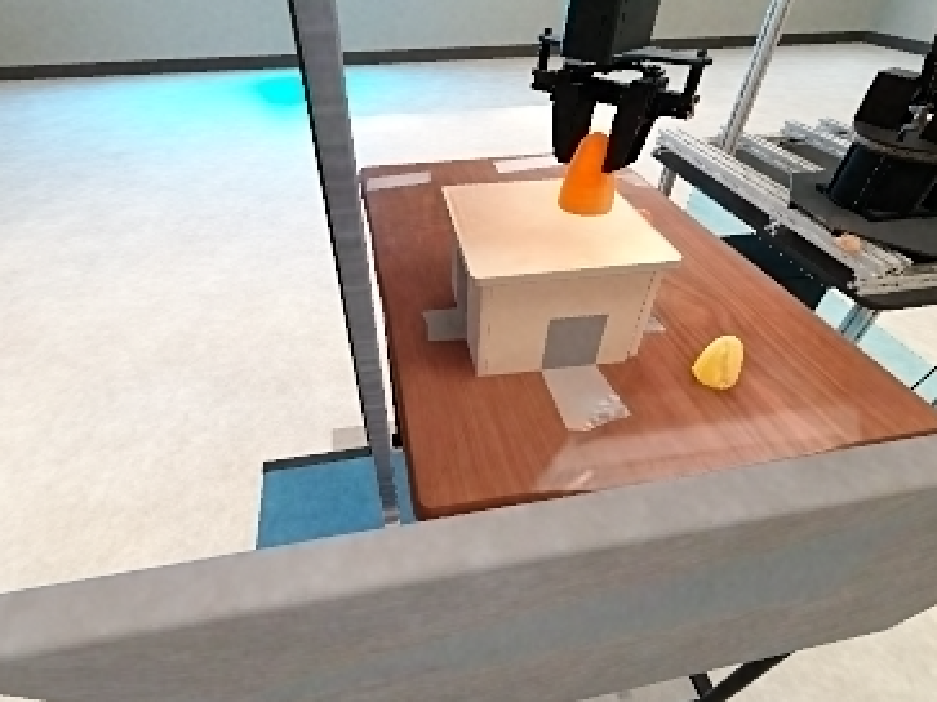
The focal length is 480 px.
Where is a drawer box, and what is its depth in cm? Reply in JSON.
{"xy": [605, 277], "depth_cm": 33.0}
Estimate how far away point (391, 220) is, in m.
0.577
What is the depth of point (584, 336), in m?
0.364
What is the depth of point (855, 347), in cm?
40.1
